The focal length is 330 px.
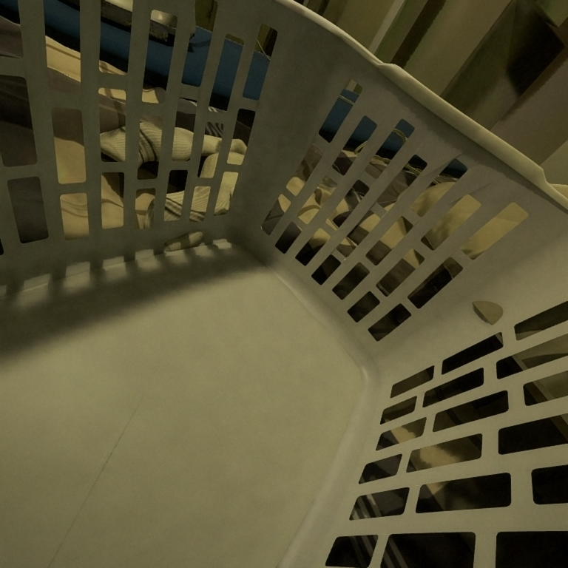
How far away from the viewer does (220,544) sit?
0.224 meters

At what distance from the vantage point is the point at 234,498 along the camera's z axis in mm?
245

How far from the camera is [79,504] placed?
0.673 ft

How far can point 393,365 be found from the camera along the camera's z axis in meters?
0.371

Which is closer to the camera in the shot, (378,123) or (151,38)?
(378,123)

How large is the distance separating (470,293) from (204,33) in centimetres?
81.9

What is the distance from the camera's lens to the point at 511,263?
11.77 inches

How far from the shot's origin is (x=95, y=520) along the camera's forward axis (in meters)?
0.204

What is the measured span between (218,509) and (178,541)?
31 millimetres

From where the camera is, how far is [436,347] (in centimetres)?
33.6

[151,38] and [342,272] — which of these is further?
[151,38]

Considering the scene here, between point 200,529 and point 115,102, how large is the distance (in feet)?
1.631

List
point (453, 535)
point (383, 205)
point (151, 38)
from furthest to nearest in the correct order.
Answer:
point (151, 38), point (383, 205), point (453, 535)

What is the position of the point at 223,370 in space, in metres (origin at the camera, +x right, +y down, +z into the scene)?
(-0.057, 0.081, 0.309)

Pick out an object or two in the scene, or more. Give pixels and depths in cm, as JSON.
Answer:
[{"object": "white laundry basket", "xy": [108, 430], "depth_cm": 23.7}]

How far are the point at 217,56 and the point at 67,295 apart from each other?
9.64 inches

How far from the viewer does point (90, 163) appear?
267mm

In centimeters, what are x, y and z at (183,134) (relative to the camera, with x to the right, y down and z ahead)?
(-13.7, -20.4, 44.8)
